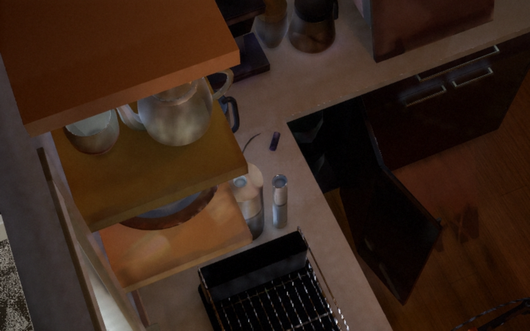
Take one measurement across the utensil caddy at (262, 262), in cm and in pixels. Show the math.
Physical span ≈ 31.2 cm
Edge pixels: (201, 287), (306, 245)
Span in pixels = √((306 − 201)² + (287 − 245)²) = 113 px
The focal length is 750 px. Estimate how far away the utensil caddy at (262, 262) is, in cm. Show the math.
Depth = focal length × physical span ÷ span in pixels = 750 × 31.2 ÷ 113 = 207.1 cm
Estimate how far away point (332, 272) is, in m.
2.21
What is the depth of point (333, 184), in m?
3.23
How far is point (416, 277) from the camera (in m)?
2.69
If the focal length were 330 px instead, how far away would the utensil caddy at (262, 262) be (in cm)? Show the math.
Depth = focal length × physical span ÷ span in pixels = 330 × 31.2 ÷ 113 = 91.1 cm
